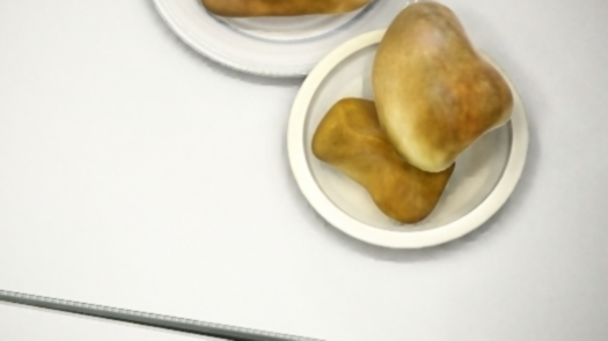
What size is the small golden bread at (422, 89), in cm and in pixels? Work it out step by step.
Physical span ~ 7.4 cm
Endpoints: (379, 122), (478, 49)
Span in pixels = sqrt((478 - 379)**2 + (122 - 49)**2) = 123 px
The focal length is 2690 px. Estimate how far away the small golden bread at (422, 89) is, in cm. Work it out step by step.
Distance = focal length * physical span / span in pixels = 2690 * 7.4 / 123 = 161.8 cm
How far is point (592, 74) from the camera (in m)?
1.681
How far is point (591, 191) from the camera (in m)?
1.652
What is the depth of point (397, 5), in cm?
170.0
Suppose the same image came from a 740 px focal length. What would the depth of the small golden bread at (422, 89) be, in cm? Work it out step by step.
Distance = focal length * physical span / span in pixels = 740 * 7.4 / 123 = 44.5 cm
